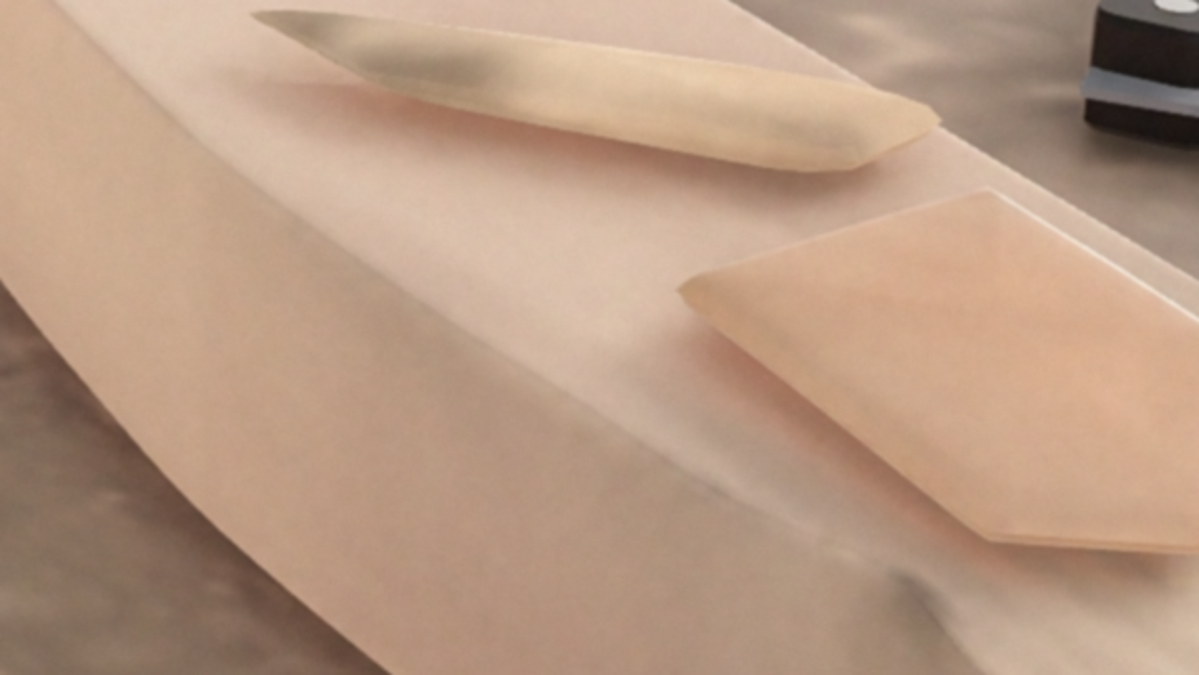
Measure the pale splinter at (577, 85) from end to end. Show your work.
Actual size ≈ 5.2 cm
Endpoints: (291, 38), (913, 142)
Size in pixels = √((913 - 291)² + (142 - 38)²) = 631 px
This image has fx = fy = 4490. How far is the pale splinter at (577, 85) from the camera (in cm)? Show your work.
Distance from the camera = focal length × actual size / size in pixels = 4490 × 5.2 / 631 = 37.0 cm
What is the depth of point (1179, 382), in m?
0.309
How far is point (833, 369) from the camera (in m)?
0.308
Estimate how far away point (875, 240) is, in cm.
32.9
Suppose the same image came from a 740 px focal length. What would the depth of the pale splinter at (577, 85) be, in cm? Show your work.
Distance from the camera = focal length × actual size / size in pixels = 740 × 5.2 / 631 = 6.1 cm
